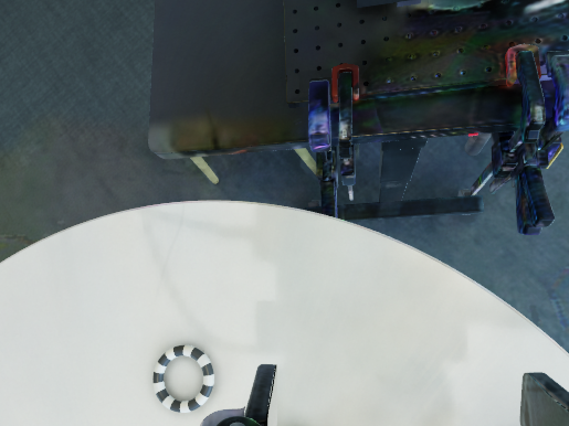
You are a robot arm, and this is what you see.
camera distance the spot at pixel x=272, y=105 minus the spot at pixel x=320, y=247	9.4 cm
camera range to the spot at pixel x=394, y=328	37.1 cm
viewer distance to the spot at pixel x=213, y=240	42.3 cm
which nearer the spot at pixel x=44, y=330 or the spot at pixel x=327, y=406	the spot at pixel x=327, y=406
camera-to-spot at pixel x=96, y=422 distance	41.0 cm
Distance (the spot at pixel x=320, y=247, the spot at pixel x=44, y=330)	30.2 cm
